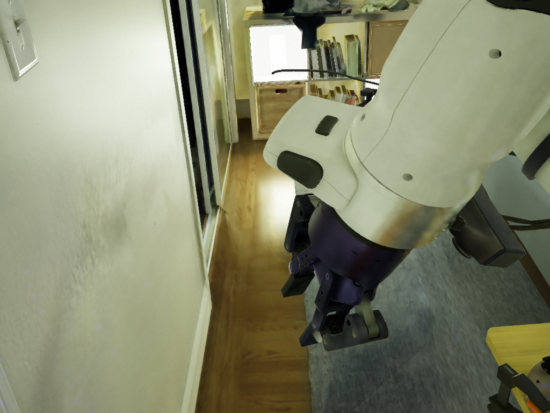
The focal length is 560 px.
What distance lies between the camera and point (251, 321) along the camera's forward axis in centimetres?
219.1

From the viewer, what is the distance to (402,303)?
87.59 inches

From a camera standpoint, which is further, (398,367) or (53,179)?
(398,367)

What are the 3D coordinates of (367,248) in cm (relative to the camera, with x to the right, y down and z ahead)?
(6.2, 2.8, 37.6)

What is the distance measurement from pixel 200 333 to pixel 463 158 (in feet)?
5.90

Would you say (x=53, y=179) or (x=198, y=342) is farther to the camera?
(x=198, y=342)

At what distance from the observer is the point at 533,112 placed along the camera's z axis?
27.9cm

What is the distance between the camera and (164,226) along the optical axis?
1583 millimetres

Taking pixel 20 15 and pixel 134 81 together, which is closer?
pixel 20 15

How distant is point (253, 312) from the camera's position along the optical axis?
7.336 feet

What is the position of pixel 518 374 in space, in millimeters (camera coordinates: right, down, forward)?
(363, 251, 842)

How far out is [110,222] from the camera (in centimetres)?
111.6

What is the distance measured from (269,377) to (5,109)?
1450mm

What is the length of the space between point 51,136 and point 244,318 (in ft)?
4.84

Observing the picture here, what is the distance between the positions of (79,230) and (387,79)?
0.76 meters

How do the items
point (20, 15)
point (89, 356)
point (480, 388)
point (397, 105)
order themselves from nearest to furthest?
1. point (397, 105)
2. point (20, 15)
3. point (89, 356)
4. point (480, 388)

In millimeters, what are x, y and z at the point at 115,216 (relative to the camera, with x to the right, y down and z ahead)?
(-325, 21, 1145)

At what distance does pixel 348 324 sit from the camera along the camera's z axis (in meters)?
0.43

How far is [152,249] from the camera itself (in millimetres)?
1432

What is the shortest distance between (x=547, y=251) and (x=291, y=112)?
1671 mm

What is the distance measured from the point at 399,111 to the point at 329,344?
0.732 ft

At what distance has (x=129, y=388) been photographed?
3.887ft

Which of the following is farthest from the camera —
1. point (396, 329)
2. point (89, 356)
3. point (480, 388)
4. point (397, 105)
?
point (396, 329)
